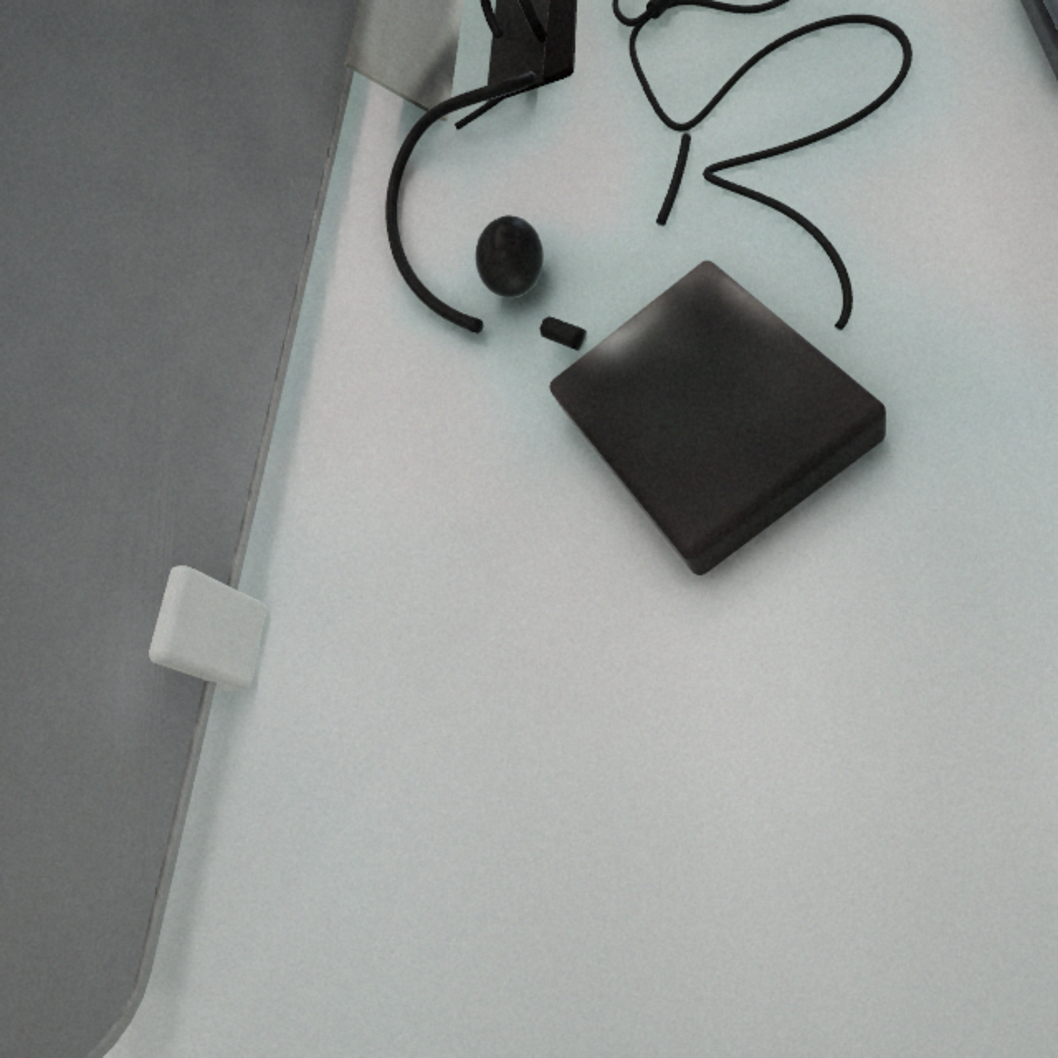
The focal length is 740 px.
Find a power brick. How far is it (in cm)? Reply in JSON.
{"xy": [716, 425], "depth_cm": 25.8}
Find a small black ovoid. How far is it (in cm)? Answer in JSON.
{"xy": [508, 262], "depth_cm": 32.5}
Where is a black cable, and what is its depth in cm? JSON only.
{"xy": [900, 35], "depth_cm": 32.2}
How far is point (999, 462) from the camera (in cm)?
23.8
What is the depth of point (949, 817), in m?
0.205
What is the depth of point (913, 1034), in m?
0.189
